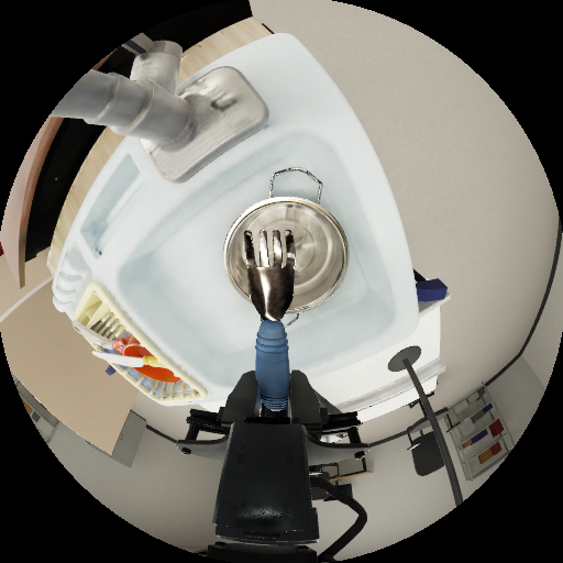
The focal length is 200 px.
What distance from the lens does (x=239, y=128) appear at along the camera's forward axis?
0.256 feet

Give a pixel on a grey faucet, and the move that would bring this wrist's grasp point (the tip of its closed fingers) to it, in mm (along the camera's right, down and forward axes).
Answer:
[157,113], offset (-48, -143, -81)

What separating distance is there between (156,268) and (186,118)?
159mm

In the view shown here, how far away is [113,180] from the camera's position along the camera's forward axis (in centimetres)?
9.9

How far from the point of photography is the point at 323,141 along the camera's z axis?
8.9 centimetres

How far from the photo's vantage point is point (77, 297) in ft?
0.468

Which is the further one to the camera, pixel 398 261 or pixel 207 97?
pixel 398 261

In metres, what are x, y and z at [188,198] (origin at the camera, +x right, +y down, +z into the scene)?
(-0.058, -0.052, 0.105)

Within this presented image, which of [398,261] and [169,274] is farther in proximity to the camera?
[169,274]

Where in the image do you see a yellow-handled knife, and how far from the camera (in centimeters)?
(146,361), 19.9 centimeters

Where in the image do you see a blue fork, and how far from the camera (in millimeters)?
(273, 349), 106 millimeters

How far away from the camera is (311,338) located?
196mm

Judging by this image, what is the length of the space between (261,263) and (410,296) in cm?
11.9

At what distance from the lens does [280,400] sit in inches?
4.74

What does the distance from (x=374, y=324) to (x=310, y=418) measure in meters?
0.114

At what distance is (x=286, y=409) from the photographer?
0.788 feet

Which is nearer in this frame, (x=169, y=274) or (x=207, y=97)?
(x=207, y=97)

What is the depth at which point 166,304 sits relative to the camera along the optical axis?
186 millimetres

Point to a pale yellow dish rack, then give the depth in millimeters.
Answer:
(98, 304), 164 millimeters

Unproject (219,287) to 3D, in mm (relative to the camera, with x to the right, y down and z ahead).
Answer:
(-66, 6, 201)

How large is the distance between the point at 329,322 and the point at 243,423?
0.154m
